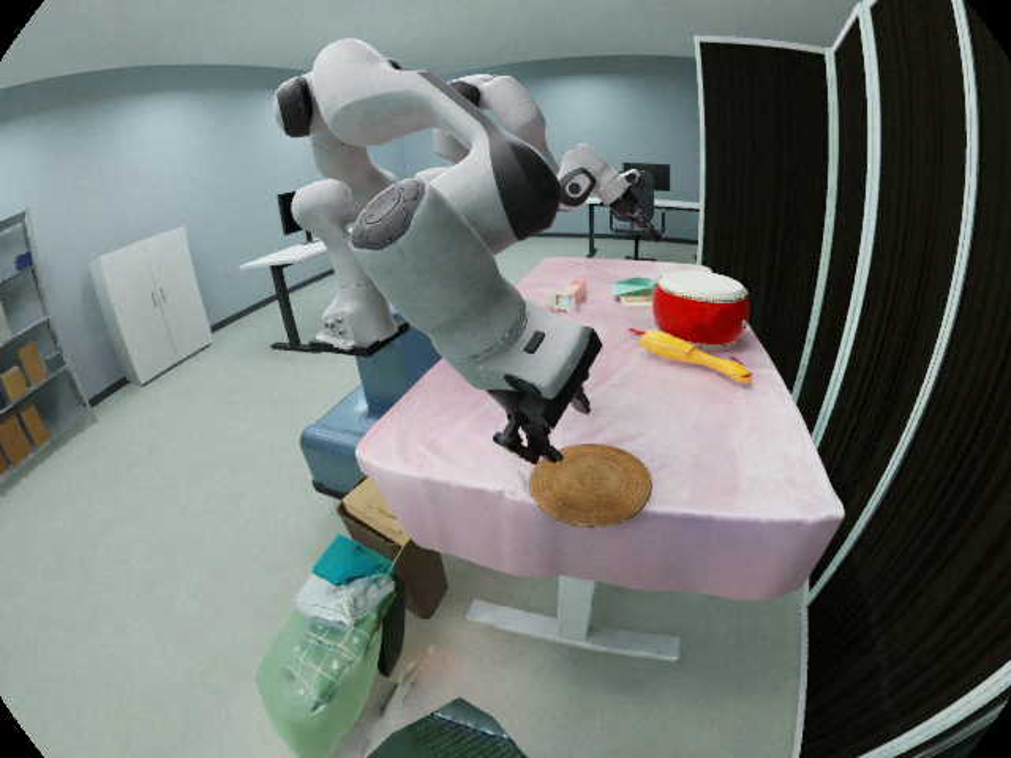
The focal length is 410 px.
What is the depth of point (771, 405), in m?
0.611
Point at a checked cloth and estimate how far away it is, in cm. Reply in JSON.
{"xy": [334, 671], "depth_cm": 63.2}
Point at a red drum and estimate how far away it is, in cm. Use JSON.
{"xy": [678, 307], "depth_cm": 79.6}
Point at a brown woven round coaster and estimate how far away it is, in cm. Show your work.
Location: (601, 488)
Edges: (529, 485), (652, 485)
Apparent size = 652 - 529 = 123 px
True size ~ 15.5 cm
Distance from the camera = focal length * true size / apparent size = 410 * 15.5 / 123 = 51.7 cm
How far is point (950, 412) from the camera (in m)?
0.421
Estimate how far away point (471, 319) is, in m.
0.305
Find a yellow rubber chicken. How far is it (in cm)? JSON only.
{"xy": [654, 343], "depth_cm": 78.0}
